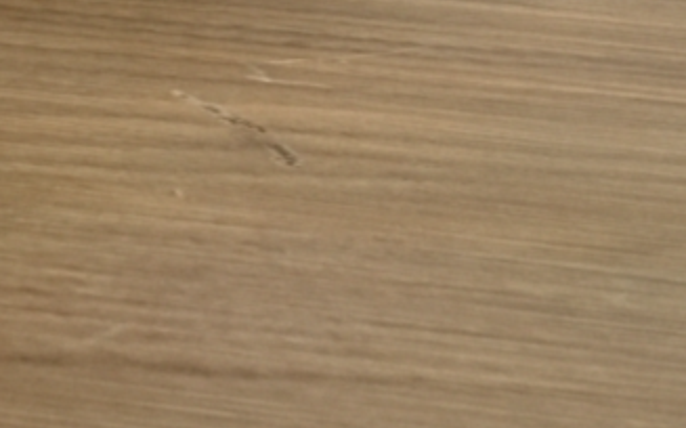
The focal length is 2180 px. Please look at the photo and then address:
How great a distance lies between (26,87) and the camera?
474 millimetres

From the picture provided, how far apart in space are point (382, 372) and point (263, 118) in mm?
85

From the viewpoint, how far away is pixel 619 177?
0.449m

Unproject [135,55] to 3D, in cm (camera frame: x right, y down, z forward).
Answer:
(-4.6, -3.5, 48.4)

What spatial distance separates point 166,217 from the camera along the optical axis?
43.7 centimetres

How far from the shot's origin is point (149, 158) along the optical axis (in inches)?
17.85

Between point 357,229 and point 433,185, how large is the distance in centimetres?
2.2

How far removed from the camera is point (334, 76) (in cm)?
47.8

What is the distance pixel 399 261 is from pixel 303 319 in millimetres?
26

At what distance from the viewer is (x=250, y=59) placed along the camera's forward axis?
1.586 ft

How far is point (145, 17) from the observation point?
497mm

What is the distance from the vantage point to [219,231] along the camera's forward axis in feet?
1.423

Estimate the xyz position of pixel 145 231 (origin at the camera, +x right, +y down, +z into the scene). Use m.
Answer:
(-0.039, 0.004, 0.433)

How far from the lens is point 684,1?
50.5 centimetres

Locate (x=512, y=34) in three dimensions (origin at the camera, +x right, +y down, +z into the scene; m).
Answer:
(0.038, -0.041, 0.493)

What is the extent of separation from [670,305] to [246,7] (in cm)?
13.6
